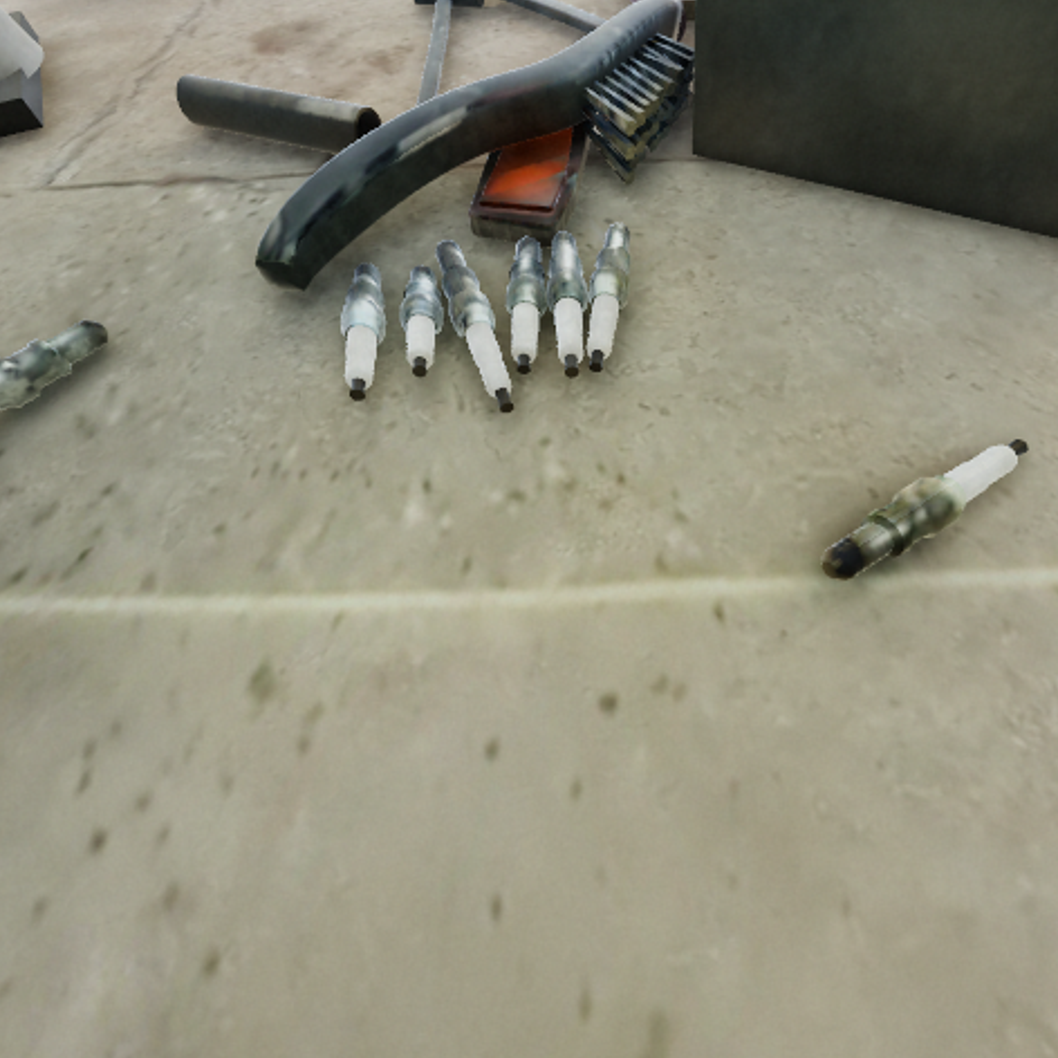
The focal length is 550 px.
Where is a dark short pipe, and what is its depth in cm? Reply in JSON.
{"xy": [292, 124], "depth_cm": 30.7}
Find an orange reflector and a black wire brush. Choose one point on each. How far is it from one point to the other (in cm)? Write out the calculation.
Orange reflector: at (534, 171), depth ≈ 27.8 cm
Black wire brush: at (474, 119), depth ≈ 26.8 cm
Gap across the image ≈ 3.4 cm
Depth gap = 27.8 - 26.8 = 1.0 cm
Straight-line distance = √(gap across the image² + depth gap²) = √(3.4² + 1.0²) = 3.5 cm
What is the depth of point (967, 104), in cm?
23.9
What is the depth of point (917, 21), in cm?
22.8
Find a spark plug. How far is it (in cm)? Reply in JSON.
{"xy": [50, 364], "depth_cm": 22.3}
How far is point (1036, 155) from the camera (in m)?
0.24
